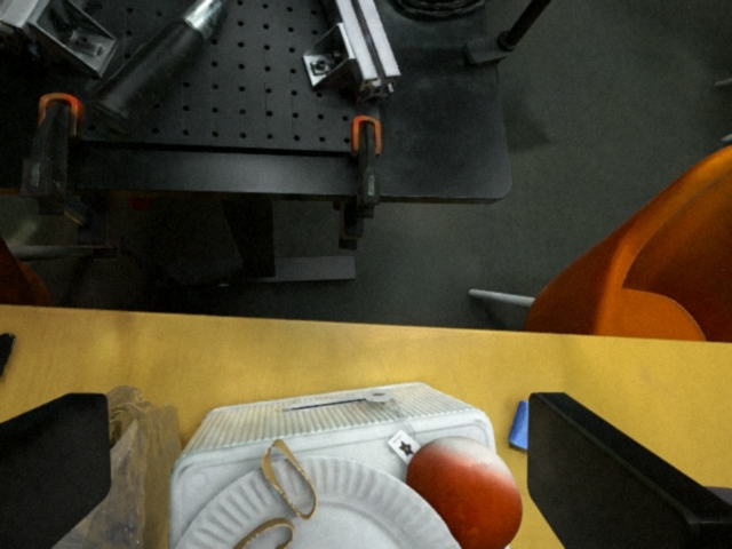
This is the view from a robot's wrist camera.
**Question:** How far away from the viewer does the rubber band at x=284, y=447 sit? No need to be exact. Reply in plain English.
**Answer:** The rubber band at x=284, y=447 sits about 10 inches away.

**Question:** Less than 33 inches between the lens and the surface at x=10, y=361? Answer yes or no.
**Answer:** Yes.

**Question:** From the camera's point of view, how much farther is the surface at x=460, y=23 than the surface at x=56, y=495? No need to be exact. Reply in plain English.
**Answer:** 15 inches.

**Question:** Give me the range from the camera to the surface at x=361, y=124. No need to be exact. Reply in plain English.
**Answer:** Close to 15 inches.

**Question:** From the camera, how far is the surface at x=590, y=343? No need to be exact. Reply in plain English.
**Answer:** The surface at x=590, y=343 sits about 22 inches away.

